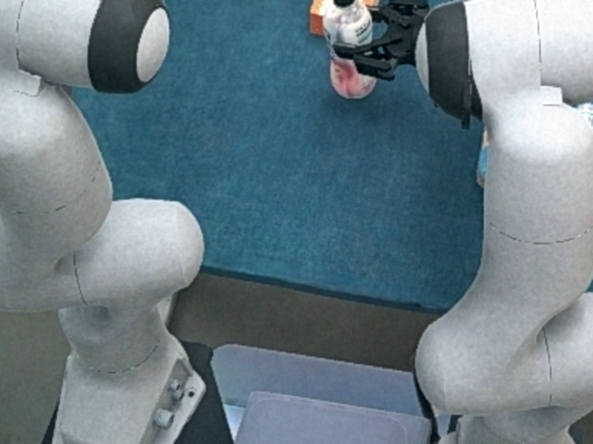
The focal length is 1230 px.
Distance of pixel x=129, y=354 from the lens (inches)?
=> Pixel x=129, y=354 is at a depth of 58.1 inches.
Is pixel x=20, y=25 less than 20 inches away from where the picture was taken? True or false?
=> false
Is distance camera to pixel x=2, y=94 smaller than 50 inches? True or false?
=> true
Depth to pixel x=100, y=63, please. In inches, please.
=> From where the picture was taken, pixel x=100, y=63 is about 42.1 inches away.
How much distance lies between pixel x=29, y=126 and pixel x=447, y=392, point to point (inches)?
=> Taking depth into account, pixel x=29, y=126 and pixel x=447, y=392 are 18.8 inches apart.
the depth at pixel x=29, y=126 (inches)?
=> In this image, the depth of pixel x=29, y=126 is roughly 43.1 inches.
how far away is pixel x=20, y=25 from pixel x=2, y=94
In inches, please.
=> Between pixel x=2, y=94 and pixel x=20, y=25, the distance is 2.7 inches.
